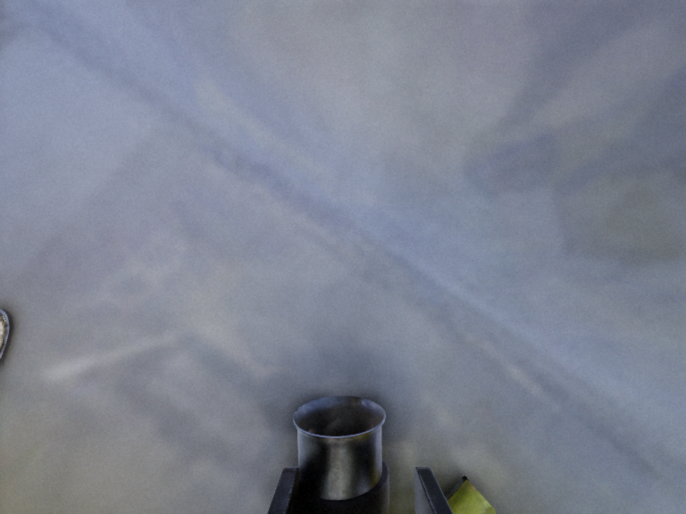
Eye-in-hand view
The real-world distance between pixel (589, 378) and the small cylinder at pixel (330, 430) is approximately 5.2 inches.
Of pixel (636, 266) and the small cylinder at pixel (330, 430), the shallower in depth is pixel (636, 266).
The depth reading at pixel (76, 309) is 5.8 inches.
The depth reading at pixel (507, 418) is 5.9 inches.
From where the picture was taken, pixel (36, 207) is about 6.1 inches away.
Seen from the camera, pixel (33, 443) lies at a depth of 5.4 inches.
